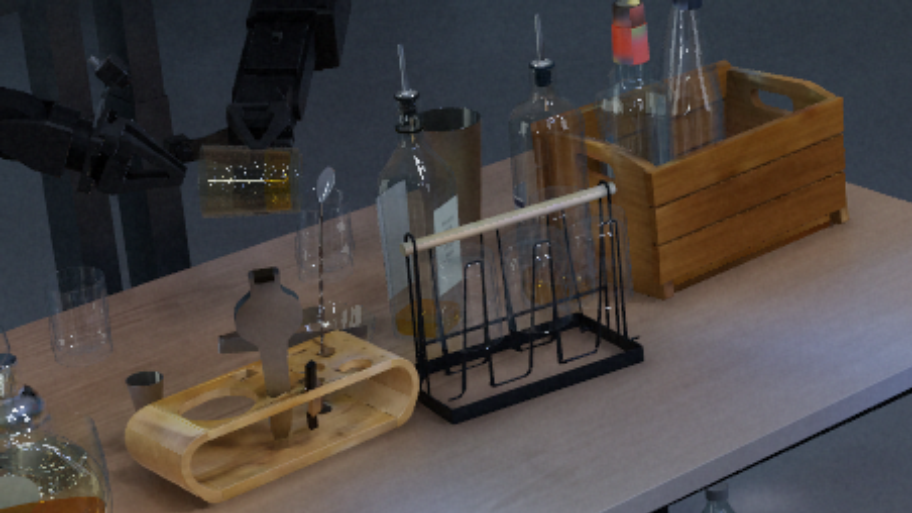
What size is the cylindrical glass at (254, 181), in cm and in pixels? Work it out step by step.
Physical size ≈ 11.5 cm
Edges: (197, 181), (304, 181)
Size in pixels = 304 - 197 = 107 px
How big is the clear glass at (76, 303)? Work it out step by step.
Physical size ≈ 10.9 cm
Edges: (72, 267), (84, 365)
Size in pixels = sqrt((84 - 72)^2 + (365 - 267)^2) = 99 px
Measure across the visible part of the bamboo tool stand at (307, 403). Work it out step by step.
Physical size ≈ 28.4 cm
Edges: (147, 468), (411, 362)
Size in pixels = sqrt((411 - 147)^2 + (468 - 362)^2) = 284 px
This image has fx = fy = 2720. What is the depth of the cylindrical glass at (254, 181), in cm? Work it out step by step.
Distance from the camera = focal length * physical size / size in pixels = 2720 * 11.5 / 107 = 292.3 cm
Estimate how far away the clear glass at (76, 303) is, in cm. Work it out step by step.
Distance from the camera = focal length * physical size / size in pixels = 2720 * 10.9 / 99 = 299.5 cm
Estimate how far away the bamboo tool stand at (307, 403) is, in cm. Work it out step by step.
Distance from the camera = focal length * physical size / size in pixels = 2720 * 28.4 / 284 = 272.0 cm
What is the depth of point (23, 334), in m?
2.98
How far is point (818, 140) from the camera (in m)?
3.06
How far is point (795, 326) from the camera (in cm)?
288.4
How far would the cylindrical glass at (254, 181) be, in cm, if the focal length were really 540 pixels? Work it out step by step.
Distance from the camera = focal length * physical size / size in pixels = 540 * 11.5 / 107 = 58.0 cm
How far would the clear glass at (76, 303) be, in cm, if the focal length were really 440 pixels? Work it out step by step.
Distance from the camera = focal length * physical size / size in pixels = 440 * 10.9 / 99 = 48.4 cm
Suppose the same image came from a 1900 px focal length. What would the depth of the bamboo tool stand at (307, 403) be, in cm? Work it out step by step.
Distance from the camera = focal length * physical size / size in pixels = 1900 * 28.4 / 284 = 190.0 cm
